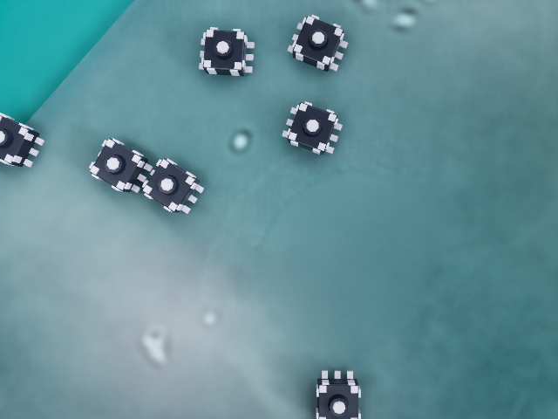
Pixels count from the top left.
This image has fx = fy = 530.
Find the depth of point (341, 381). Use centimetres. The range from the camera to point (341, 381) is 9.9 centimeters.
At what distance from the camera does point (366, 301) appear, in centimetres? Relative to the camera, point (366, 301) sits at a depth of 10.3 centimeters.
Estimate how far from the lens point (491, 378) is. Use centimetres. Point (491, 378) appears at a camera distance of 10.1 centimeters.
